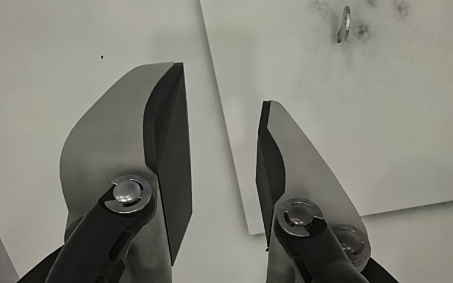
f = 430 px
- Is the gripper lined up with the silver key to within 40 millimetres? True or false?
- False.
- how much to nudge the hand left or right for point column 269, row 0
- 21 millimetres right.
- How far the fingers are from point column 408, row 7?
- About 176 millimetres.
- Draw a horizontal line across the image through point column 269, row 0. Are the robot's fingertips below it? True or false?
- True.
